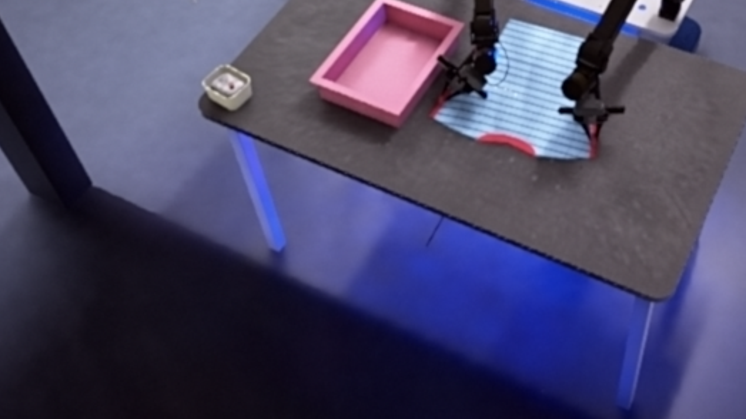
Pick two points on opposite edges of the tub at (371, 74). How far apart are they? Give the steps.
True span ≈ 27.8 cm
Opposite edges: (351, 30), (428, 86)
Span in the image = √((428 − 351)² + (86 − 30)²) = 95 px
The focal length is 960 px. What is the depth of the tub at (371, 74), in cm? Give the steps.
Depth = focal length × true span / span in the image = 960 × 27.8 / 95 = 280.9 cm
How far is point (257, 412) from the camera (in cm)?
281.2
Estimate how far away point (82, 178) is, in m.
3.320
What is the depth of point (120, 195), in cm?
334.1
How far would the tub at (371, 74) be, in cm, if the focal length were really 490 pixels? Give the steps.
Depth = focal length × true span / span in the image = 490 × 27.8 / 95 = 143.4 cm
